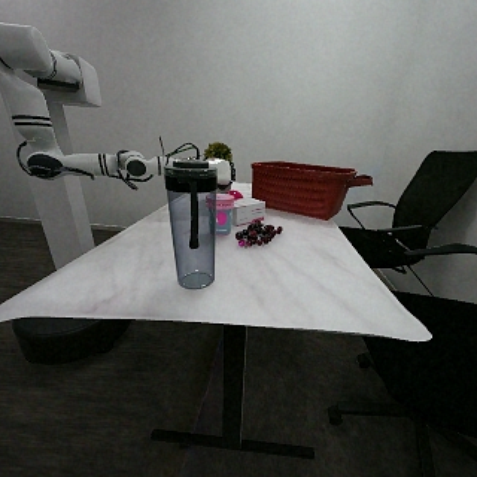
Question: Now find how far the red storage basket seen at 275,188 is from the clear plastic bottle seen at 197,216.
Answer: 58cm.

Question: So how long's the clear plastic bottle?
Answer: 21cm.

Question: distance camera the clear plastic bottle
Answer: 34cm.

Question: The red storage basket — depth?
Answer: 88cm.

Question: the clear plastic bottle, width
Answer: 7cm.

